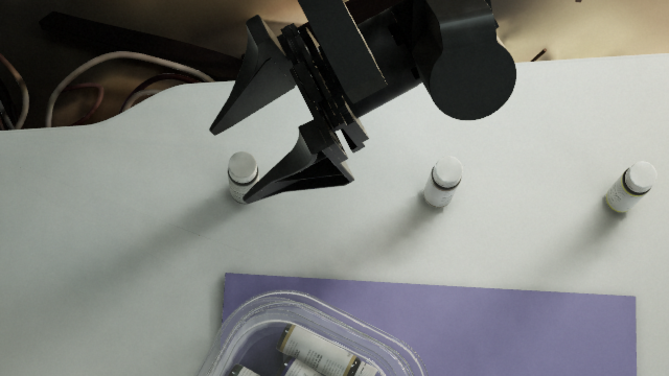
Question: How far does point x=89, y=281 sit from the bottle at x=617, y=194, in mm? Format: JSON
Answer: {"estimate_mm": 420}

Question: If I'm looking through this camera, how far away is the bottle at x=617, y=194, in mm? Format: JSON
Answer: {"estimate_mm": 1108}

Question: What is the distance between the camera and point x=31, y=8, in mm? Format: JSON
Answer: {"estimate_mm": 1958}

Question: what depth is point x=89, y=281 at
Give it in mm. Format: JSON
Answer: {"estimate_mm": 1114}

Question: Compute the depth of point x=269, y=93 in camera coordinates. Give it in mm. Format: JSON
Answer: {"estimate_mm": 1027}

Question: distance from camera to point x=486, y=187, in mm? Format: JSON
Answer: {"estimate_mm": 1144}

Question: Going by depth from the camera, is point x=505, y=29 the nearer one relative to point x=455, y=366? Format: JSON
Answer: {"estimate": false}

